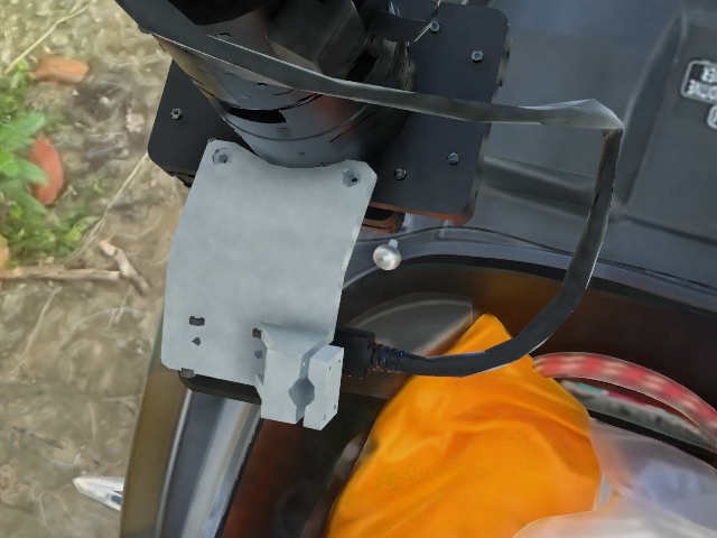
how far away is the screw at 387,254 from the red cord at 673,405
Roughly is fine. about 14 cm
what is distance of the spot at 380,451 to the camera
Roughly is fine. about 51 cm
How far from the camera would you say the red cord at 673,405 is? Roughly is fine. about 49 cm
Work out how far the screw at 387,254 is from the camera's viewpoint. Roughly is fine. about 47 cm
